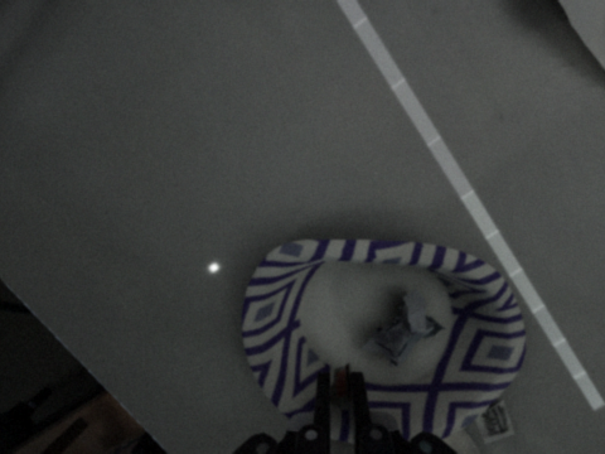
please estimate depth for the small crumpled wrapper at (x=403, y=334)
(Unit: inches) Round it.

approx. 6in

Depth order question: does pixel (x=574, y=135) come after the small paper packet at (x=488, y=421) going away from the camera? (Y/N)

N

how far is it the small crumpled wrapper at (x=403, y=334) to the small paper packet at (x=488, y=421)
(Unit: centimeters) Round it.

approx. 11cm

